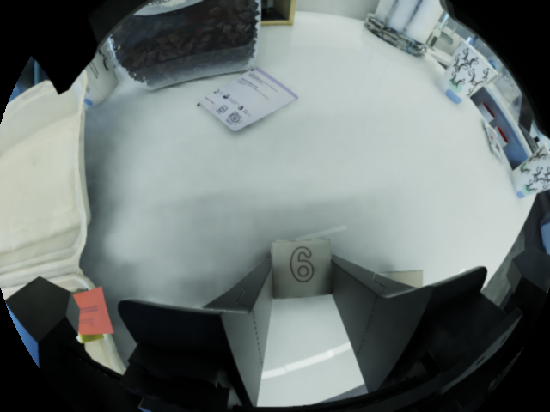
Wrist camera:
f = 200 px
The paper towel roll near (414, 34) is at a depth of 22.4 cm.
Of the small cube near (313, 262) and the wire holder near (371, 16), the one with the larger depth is the wire holder.
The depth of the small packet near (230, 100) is 16.0 cm.
